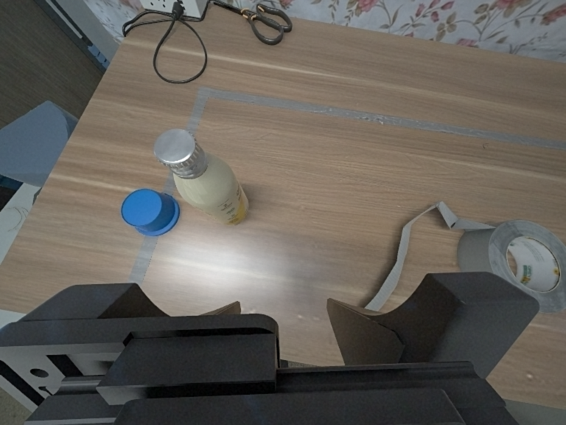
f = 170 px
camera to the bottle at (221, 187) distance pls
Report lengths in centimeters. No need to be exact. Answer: 19 centimeters
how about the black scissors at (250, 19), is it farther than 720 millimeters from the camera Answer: no
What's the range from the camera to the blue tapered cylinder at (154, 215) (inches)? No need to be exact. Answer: 11 inches
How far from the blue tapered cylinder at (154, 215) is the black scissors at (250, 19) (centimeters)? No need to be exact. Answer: 50 centimeters
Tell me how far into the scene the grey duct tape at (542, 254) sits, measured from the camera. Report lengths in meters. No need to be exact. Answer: 0.28 meters
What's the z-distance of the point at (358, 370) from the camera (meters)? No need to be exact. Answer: 0.03 meters
